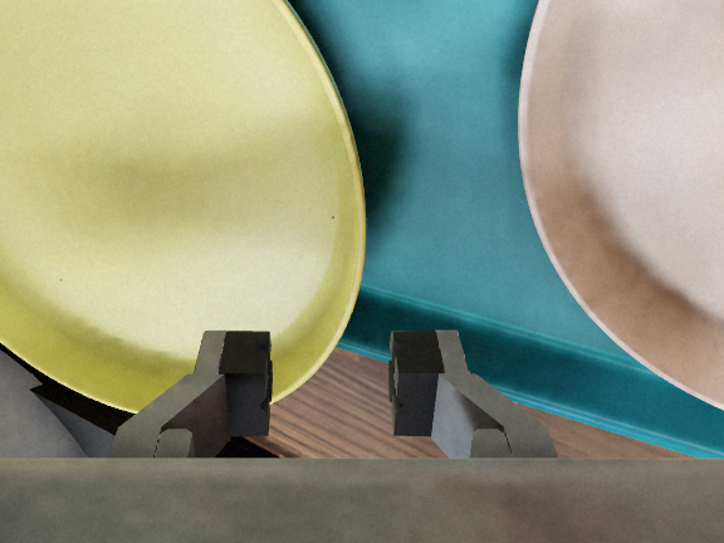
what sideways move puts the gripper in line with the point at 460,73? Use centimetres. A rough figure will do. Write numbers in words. three centimetres right
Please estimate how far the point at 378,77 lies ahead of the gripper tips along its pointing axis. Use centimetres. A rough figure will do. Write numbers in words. seven centimetres
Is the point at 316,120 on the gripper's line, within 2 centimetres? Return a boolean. false
